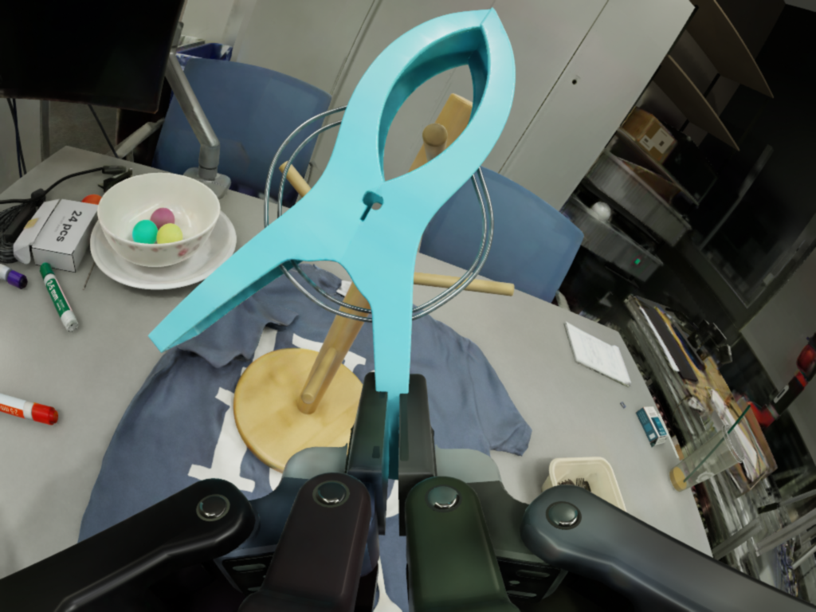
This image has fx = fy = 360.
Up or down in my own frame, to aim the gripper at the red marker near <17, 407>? Move down.
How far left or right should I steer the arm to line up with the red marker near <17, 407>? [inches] 14.8 inches left, roughly.
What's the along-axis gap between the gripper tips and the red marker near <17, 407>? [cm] Roughly 6.7 centimetres.
